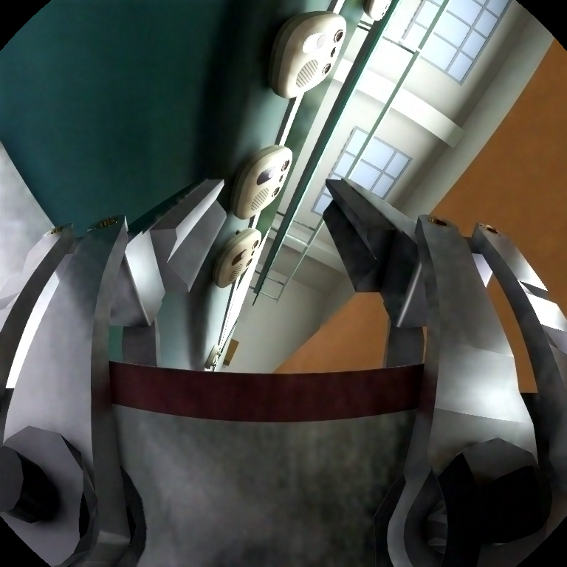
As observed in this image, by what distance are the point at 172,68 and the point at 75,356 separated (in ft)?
0.46

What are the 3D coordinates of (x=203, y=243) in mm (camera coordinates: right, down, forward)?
(-28, -14, 84)

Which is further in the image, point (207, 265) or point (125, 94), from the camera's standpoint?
point (207, 265)

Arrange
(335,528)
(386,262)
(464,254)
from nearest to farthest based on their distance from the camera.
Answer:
(335,528)
(464,254)
(386,262)

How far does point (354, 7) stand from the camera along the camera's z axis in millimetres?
246

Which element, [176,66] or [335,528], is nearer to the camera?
[335,528]

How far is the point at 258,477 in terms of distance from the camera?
1.5 cm

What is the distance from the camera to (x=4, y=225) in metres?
0.04

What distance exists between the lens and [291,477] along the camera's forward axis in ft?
0.05

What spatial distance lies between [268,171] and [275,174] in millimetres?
25

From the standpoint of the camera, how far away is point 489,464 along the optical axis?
0.029 ft

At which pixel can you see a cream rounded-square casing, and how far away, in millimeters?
(257, 180), 286 millimeters

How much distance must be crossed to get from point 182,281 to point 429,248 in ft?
0.19

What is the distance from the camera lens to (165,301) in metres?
0.25

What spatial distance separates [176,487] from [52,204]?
110mm

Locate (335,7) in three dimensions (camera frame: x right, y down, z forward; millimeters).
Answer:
(69, -367, 183)

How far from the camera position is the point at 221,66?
0.398ft

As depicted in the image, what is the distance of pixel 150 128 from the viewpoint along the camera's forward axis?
0.338 feet
